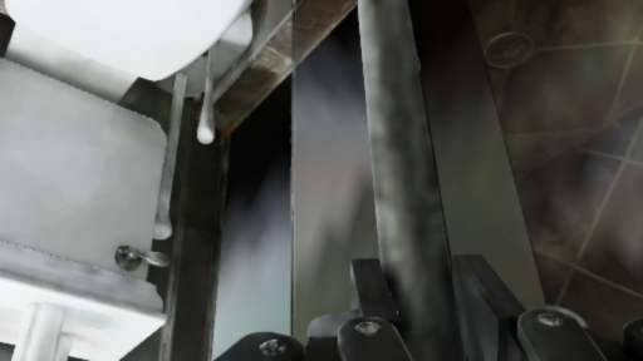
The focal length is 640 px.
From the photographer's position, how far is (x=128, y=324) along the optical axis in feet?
3.210

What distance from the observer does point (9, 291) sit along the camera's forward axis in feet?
2.906

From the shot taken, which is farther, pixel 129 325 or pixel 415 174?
pixel 129 325

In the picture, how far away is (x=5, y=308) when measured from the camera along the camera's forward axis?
0.928 m

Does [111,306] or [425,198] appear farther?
[111,306]

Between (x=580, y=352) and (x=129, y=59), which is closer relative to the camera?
(x=580, y=352)

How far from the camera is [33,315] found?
2.944 ft

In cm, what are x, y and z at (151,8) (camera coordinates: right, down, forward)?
(-25.6, -26.0, 96.2)

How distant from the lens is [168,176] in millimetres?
1263

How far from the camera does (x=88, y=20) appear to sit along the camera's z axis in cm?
97.5

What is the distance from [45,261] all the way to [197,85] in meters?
0.656

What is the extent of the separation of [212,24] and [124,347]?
0.545m

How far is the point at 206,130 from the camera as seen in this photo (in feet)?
3.931

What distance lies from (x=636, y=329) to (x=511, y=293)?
2.8 centimetres

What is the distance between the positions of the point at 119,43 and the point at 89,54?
0.058m

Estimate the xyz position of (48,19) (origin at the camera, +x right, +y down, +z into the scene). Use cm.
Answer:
(-41.4, -24.5, 97.0)

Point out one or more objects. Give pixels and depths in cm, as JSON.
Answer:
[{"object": "toilet paper roll", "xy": [35, 340], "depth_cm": 87.7}, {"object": "toilet flush lever", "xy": [157, 260], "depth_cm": 101.0}]

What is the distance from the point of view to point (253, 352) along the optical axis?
0.116 metres
